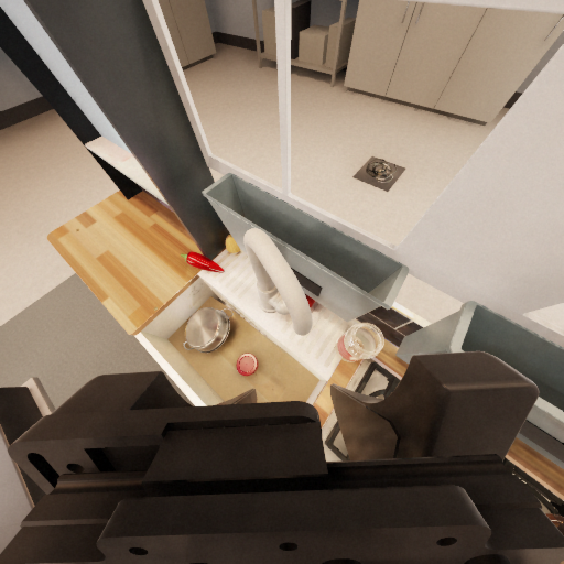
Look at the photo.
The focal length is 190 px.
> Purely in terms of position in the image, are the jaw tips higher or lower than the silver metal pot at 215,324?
lower
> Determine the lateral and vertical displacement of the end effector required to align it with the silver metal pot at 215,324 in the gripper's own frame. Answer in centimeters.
left by 14.9 / down by 9.4
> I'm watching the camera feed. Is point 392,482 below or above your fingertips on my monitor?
below
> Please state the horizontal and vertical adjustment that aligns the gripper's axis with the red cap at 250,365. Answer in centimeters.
left by 7.4 / down by 16.9
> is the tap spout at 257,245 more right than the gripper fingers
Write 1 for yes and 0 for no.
0
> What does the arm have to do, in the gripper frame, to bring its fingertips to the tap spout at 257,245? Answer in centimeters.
left by 2.9 / up by 10.4 / forward by 4.8
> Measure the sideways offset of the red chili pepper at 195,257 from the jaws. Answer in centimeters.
left by 18.5
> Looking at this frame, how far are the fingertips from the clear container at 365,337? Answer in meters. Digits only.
0.188
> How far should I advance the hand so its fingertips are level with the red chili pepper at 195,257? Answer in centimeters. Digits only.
27.0
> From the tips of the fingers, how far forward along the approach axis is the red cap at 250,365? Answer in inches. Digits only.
7.8
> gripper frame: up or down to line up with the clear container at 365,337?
down
